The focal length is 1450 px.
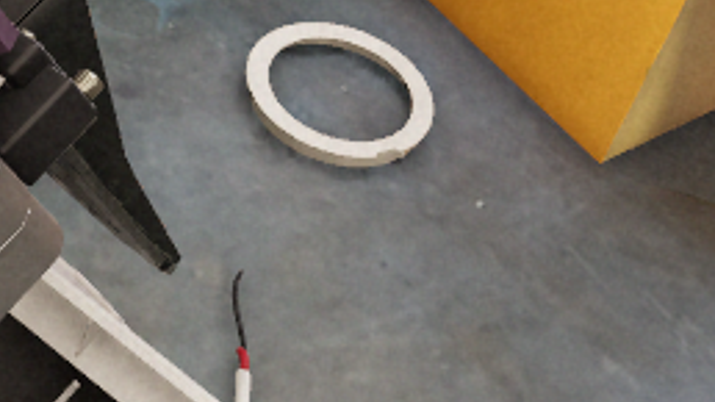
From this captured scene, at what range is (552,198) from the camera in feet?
2.130

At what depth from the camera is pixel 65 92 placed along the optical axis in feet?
0.785

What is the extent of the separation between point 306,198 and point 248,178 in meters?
0.025

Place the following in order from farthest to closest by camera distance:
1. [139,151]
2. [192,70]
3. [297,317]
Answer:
[192,70] → [139,151] → [297,317]

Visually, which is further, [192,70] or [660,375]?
[192,70]

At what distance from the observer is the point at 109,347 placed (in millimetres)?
388

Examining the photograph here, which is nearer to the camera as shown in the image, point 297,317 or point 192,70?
point 297,317

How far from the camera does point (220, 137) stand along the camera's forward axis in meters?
0.617

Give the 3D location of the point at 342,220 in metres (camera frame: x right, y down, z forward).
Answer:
(-0.006, 0.008, 0.604)

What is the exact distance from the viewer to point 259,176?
608 mm

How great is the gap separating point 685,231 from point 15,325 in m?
0.355

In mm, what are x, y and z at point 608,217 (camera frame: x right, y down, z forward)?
(113, 8, 651)

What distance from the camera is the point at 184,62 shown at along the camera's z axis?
2.109ft

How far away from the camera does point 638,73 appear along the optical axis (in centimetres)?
63.8

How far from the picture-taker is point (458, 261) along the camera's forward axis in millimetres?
606

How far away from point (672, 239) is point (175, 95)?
23.1cm

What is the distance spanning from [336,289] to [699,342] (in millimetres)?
160

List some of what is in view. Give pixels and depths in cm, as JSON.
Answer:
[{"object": "white ring", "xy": [369, 48], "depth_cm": 66.9}]
